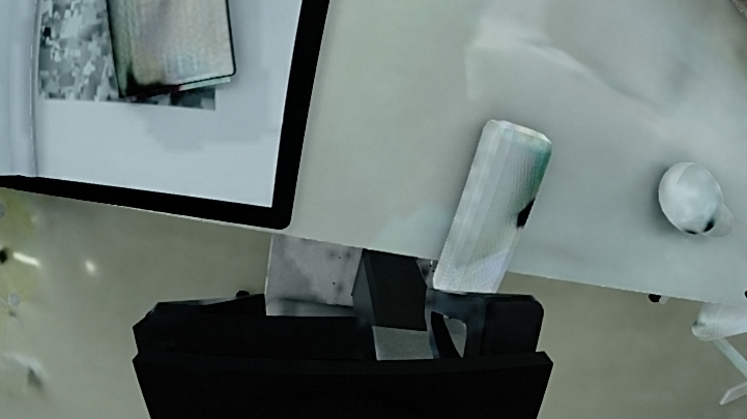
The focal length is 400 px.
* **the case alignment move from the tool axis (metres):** right 0.099; up 0.075
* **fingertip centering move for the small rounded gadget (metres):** right 0.260; up 0.052
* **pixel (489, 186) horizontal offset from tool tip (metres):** right 0.087
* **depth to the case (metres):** 0.215
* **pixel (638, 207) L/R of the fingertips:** right
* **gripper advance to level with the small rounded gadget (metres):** 0.060
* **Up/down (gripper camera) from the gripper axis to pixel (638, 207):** up
